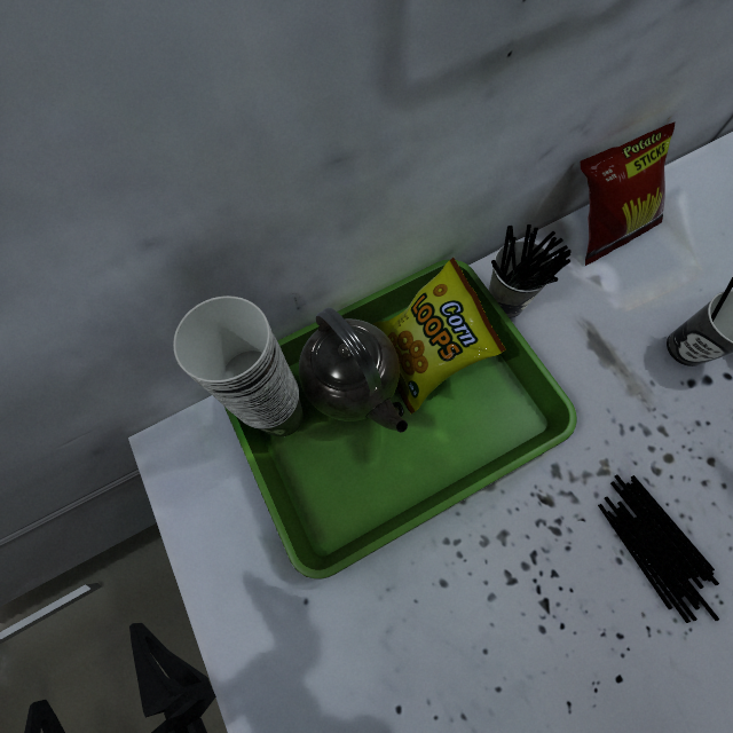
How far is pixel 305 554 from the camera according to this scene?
1.561 ft

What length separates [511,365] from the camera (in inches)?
22.17

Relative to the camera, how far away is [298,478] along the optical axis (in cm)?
52.8

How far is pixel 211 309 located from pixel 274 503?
0.780 feet

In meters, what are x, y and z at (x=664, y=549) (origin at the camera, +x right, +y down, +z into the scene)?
(0.331, 0.203, 0.481)

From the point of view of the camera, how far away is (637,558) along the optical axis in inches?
18.82

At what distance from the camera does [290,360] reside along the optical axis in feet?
1.885

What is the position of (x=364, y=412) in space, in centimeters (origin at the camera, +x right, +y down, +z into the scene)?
(-0.2, 5.3, 49.6)

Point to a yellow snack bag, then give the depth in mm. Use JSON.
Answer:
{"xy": [448, 317], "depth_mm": 500}

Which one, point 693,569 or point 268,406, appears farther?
point 693,569

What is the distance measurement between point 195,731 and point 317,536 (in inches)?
7.95

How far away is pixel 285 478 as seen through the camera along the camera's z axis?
0.529m

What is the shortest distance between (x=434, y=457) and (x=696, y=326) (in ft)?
1.128

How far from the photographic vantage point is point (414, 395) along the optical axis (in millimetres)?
536

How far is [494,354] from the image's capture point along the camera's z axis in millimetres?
478

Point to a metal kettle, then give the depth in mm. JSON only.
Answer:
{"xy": [376, 395], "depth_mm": 482}

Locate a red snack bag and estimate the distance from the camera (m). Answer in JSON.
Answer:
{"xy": [635, 210], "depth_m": 0.570}

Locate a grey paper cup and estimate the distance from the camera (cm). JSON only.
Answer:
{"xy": [498, 289], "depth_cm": 53.7}

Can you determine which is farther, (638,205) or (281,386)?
(638,205)

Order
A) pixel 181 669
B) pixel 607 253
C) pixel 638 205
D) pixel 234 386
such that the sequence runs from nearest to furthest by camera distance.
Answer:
pixel 234 386, pixel 181 669, pixel 638 205, pixel 607 253

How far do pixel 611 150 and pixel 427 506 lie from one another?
1.608 feet
